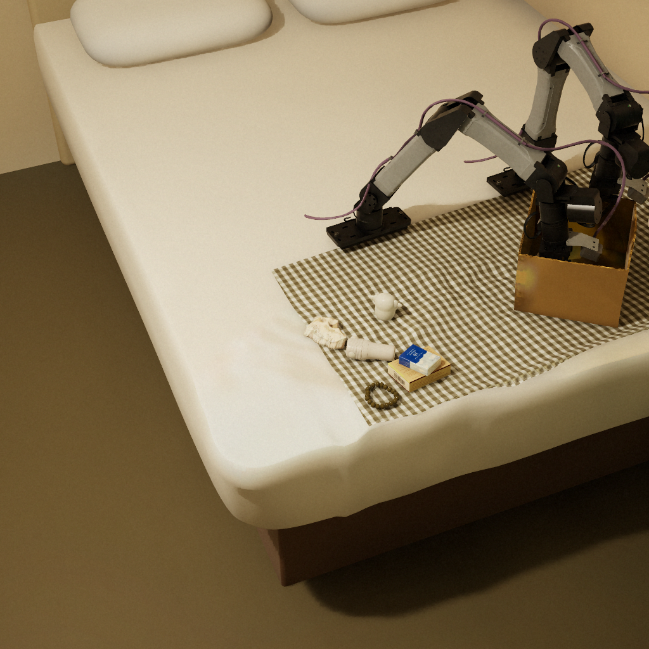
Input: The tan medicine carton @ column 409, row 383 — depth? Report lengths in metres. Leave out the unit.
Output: 2.22
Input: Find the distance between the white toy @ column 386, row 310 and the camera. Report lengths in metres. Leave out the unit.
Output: 2.39
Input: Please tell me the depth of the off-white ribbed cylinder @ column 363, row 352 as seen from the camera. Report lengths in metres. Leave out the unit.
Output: 2.30
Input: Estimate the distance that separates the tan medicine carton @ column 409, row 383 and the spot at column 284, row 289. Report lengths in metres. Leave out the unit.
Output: 0.44
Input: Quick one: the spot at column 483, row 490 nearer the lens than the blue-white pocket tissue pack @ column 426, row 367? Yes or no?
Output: no
